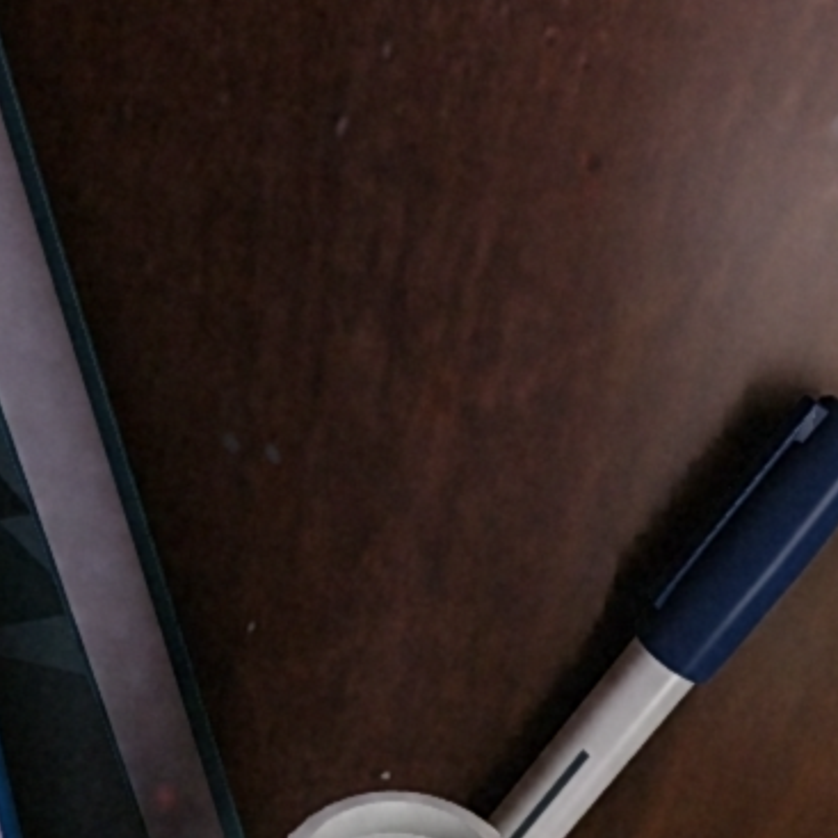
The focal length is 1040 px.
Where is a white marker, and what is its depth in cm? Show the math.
Position in the image: (533, 814)
Edges: (554, 737), (609, 783)
Span in the image = √((609 − 554)² + (783 − 737)²) = 72 px
Physical span ≈ 1.0 cm
Distance = focal length × physical span ÷ span in the image = 1040 × 1.0 ÷ 72 = 14.4 cm
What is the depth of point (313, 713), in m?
0.16
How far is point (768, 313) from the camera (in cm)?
13.9
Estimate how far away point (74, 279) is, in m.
0.14
